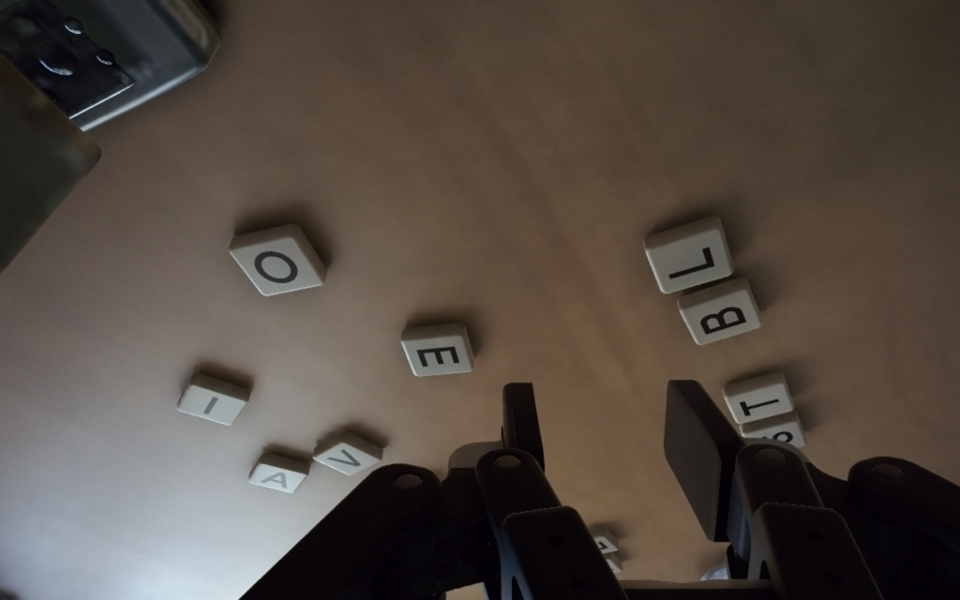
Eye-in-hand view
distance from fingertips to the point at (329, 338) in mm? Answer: Around 81 mm to the point at (329, 338).
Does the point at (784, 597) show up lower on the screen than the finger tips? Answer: Yes.
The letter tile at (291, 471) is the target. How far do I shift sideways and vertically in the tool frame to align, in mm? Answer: The in-plane displacement from the gripper axis to the letter tile at (291, 471) amounts to 101 mm left and 54 mm down.
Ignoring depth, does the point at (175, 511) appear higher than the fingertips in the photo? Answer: No.
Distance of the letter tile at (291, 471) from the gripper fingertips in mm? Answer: 130 mm, roughly.
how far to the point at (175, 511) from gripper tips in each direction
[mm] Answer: The point at (175, 511) is 161 mm left, 90 mm down and 89 mm forward.
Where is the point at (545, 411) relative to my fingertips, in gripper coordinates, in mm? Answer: The hand-frame displacement from the fingertips to the point at (545, 411) is 9 mm left, 23 mm down and 49 mm forward.
